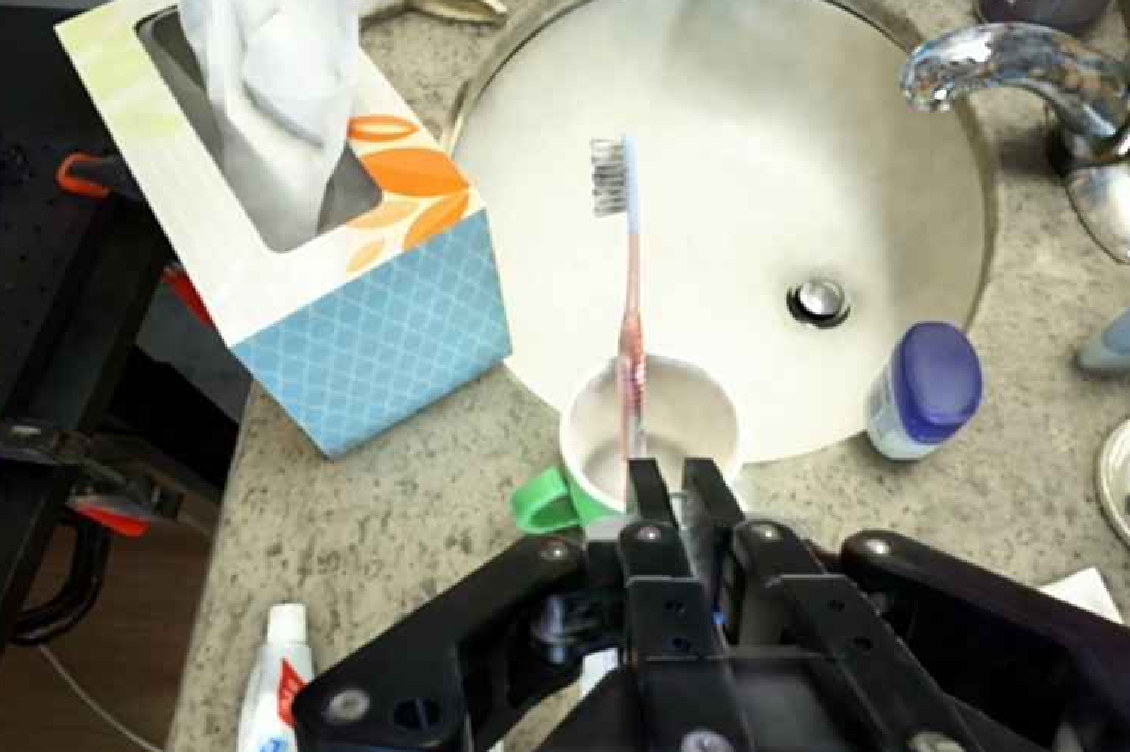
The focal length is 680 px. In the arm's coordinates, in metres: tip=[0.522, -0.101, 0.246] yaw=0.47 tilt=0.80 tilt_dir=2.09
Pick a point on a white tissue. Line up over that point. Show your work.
White tissue: pixel (302, 114)
Spot straight below the gripper: (628, 614)
Offset right in the image ≈ -0.141 m
Offset up in the image ≈ 0.197 m
Image right, in the arm's axes = (cos(yaw), sin(yaw)) = (cos(0.47), sin(0.47)) = (0.892, 0.453)
Image up, in the arm's axes = (-sin(yaw), cos(yaw)) = (-0.453, 0.892)
Move = offset right × image right + offset up × image up = -0.141 × (0.892, 0.453) + 0.197 × (-0.453, 0.892) = (-0.215, 0.112) m
New position = tip + move = (0.522, -0.101) + (-0.215, 0.112) = (0.307, 0.011) m
Distance to move = √((-0.215)² + 0.112²) = 0.242 m
Lined up before moving (within 0.02 m)? 0.242 ≥ 0.02, so no
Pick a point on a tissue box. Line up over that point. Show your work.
Tissue box: pixel (343, 306)
Spot straight below the gripper: (628, 614)
Offset right in the image ≈ -0.120 m
Offset up in the image ≈ 0.112 m
Image right, in the arm's axes = (cos(yaw), sin(yaw)) = (cos(0.47), sin(0.47)) = (0.892, 0.453)
Image up, in the arm's axes = (-sin(yaw), cos(yaw)) = (-0.453, 0.892)
Move = offset right × image right + offset up × image up = -0.120 × (0.892, 0.453) + 0.112 × (-0.453, 0.892) = (-0.158, 0.046) m
New position = tip + move = (0.522, -0.101) + (-0.158, 0.046) = (0.364, -0.055) m
Distance to move = √((-0.158)² + 0.046²) = 0.165 m
Lined up before moving (within 0.02 m)? 0.165 ≥ 0.02, so no
